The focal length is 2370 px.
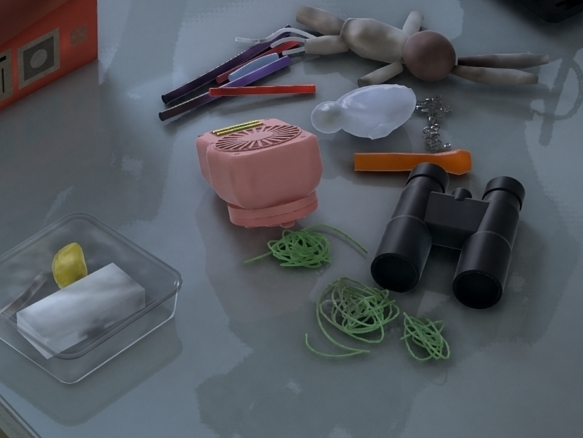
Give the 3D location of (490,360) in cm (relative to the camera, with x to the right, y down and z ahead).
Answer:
(14.6, 10.4, 173.7)

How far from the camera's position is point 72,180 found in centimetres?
187.8

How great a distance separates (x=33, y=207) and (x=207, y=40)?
261 mm

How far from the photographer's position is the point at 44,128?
1.93 metres

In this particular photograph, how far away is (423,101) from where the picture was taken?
1.97m

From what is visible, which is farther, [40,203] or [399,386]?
[40,203]

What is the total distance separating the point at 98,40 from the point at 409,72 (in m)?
0.27

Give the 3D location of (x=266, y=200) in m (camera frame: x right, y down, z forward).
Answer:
(-0.019, -0.014, 1.786)

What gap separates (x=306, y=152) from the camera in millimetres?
1788

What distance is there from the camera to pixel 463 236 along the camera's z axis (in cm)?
179.5

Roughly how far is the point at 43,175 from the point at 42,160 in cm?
1.9

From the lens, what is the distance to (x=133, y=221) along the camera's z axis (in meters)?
1.84

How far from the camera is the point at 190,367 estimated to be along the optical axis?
1721 millimetres

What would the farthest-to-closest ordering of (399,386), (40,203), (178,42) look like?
(178,42) > (40,203) > (399,386)

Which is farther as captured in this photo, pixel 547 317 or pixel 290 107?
pixel 290 107

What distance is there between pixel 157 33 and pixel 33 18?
15.6cm

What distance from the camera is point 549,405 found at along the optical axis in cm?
170.4
